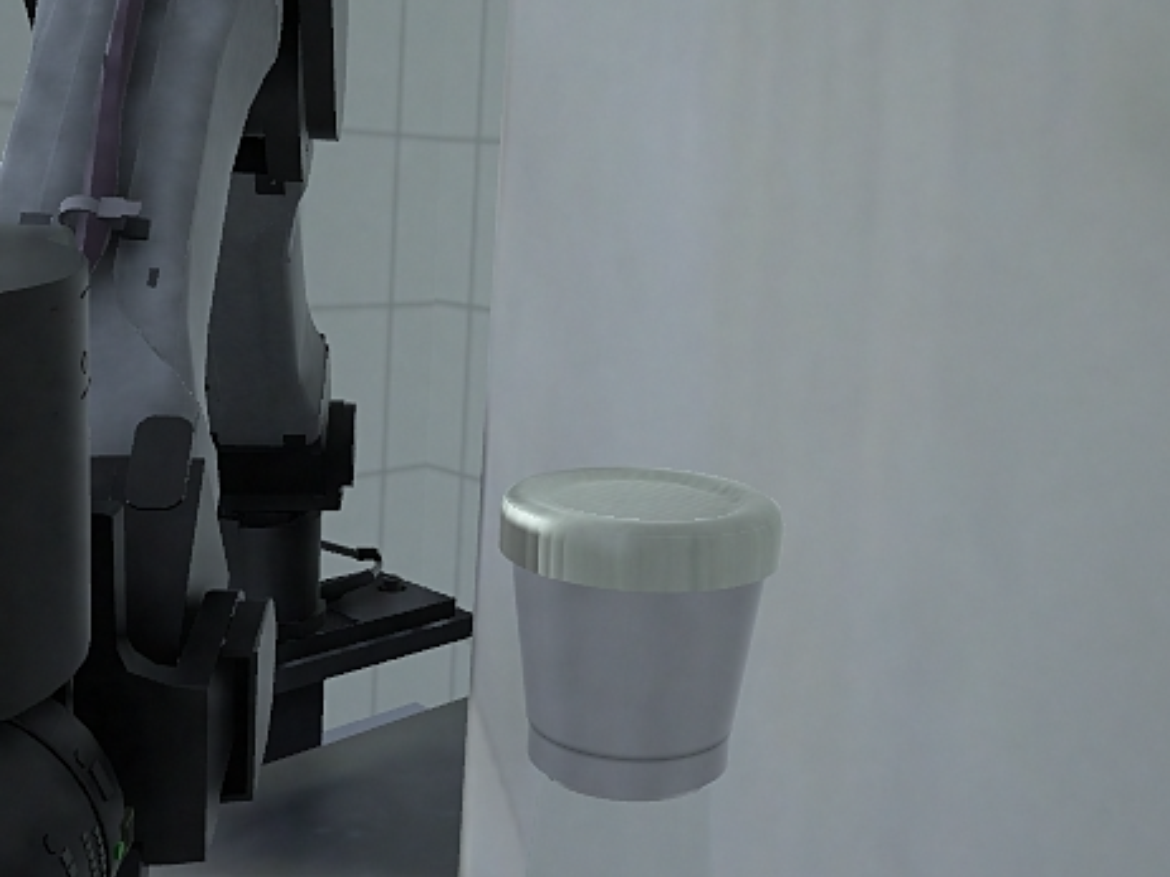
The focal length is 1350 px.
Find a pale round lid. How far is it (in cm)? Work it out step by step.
Position in the image: (723, 516)
Edges: (500, 528), (782, 528)
Span in the image = 782 − 500 = 282 px
Real span ≈ 6.2 cm
Distance = focal length × real span / span in the image = 1350 × 6.2 / 282 = 29.7 cm
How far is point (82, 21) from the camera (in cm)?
34.1
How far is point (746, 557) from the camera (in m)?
0.29
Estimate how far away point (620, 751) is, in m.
0.29
